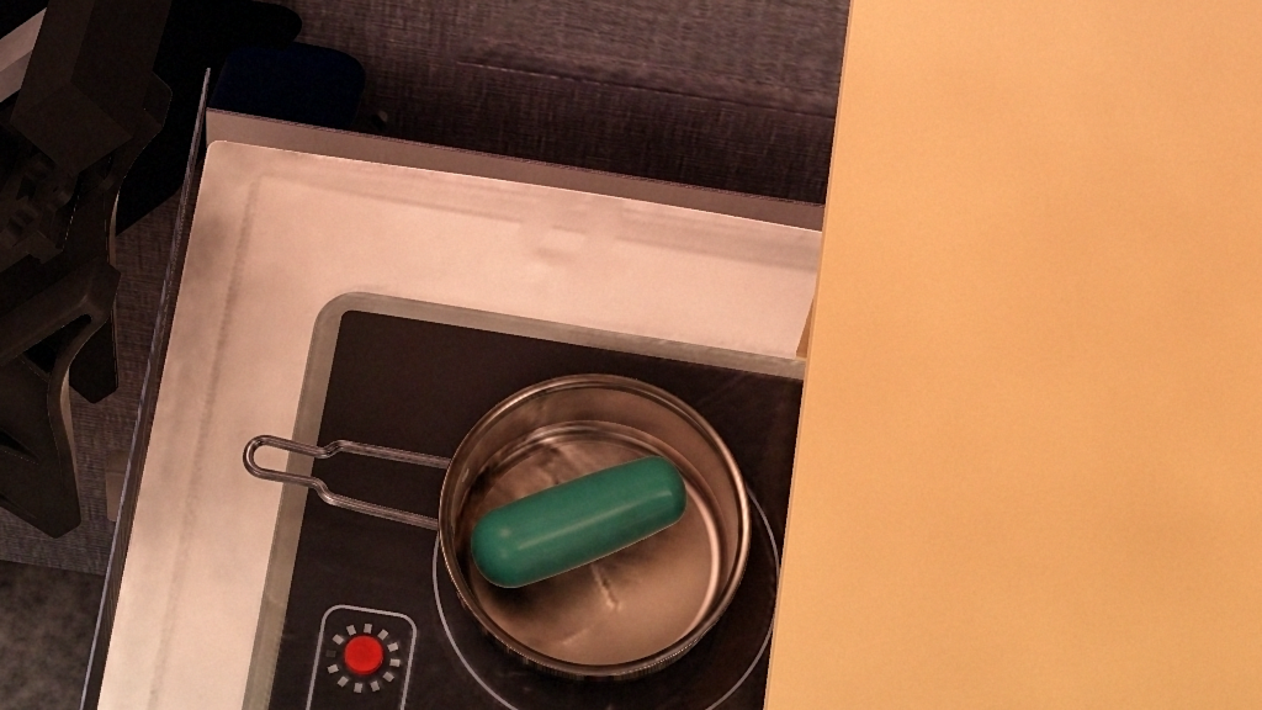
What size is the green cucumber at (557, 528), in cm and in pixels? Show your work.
Actual size ≈ 6.9 cm
Endpoints: (474, 560), (683, 482)
Apparent size = √((683 - 474)² + (560 - 482)²) = 223 px
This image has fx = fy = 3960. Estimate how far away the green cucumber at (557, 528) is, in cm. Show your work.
Distance = focal length × actual size / apparent size = 3960 × 6.9 / 223 = 122.5 cm
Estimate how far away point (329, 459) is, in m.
1.24
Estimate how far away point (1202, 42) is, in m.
0.84
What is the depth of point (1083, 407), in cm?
79.9
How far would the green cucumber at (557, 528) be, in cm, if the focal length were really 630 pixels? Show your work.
Distance = focal length × actual size / apparent size = 630 × 6.9 / 223 = 19.5 cm
